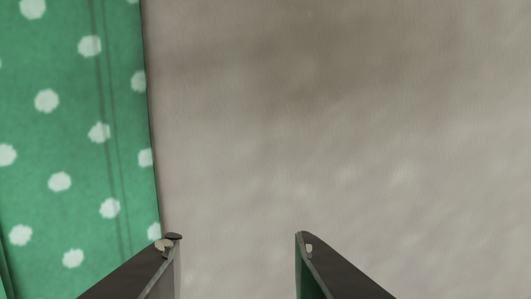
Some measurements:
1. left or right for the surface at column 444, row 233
To bring the tool in line with the surface at column 444, row 233, nudge it right.
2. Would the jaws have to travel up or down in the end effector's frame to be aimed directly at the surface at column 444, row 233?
For pointing at the surface at column 444, row 233, the required vertical shift in gripper coordinates is down.
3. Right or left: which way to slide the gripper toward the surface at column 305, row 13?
The surface at column 305, row 13 lies to the gripper's right.
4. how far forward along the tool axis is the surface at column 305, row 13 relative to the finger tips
The forward offset of the surface at column 305, row 13 from the gripper's fingertips along the approach axis is 0.165 meters.
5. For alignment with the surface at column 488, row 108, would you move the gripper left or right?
Compared with the jaws, the surface at column 488, row 108 is off to the right.
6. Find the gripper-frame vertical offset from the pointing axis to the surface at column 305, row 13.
On the wrist cam picture, the surface at column 305, row 13 is away from where the fingers aim, vertically, by 0.023 meters up.
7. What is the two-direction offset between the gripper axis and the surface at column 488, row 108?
To center the surface at column 488, row 108 on the tool axis, the gripper moves 0.137 meters right and 0.041 meters down.
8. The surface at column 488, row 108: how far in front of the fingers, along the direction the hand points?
Along where the gripper points, the separation between its tips and the surface at column 488, row 108 is 0.231 meters.
